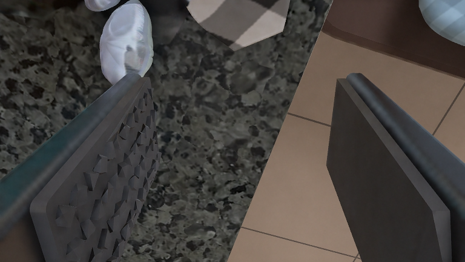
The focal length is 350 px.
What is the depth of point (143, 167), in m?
0.08
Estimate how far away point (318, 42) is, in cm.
93.7
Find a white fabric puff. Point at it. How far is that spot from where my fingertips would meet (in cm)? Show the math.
Where the fingertips would meet: at (242, 122), depth ≈ 9.0 cm
White fabric puff: at (121, 55), depth ≈ 16.2 cm
Forward = object depth - fingertip depth = 16.2 - 9.0 = 7.2 cm
Right of the fingertips ≈ -5.4 cm
Down from the fingertips ≈ -3.3 cm
Total distance = sqrt(forward^2 + right^2 + down^2) = sqrt(7.2^2 + (-5.4)^2 + (-3.3)^2) = 9.6 cm
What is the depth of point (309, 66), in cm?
96.6
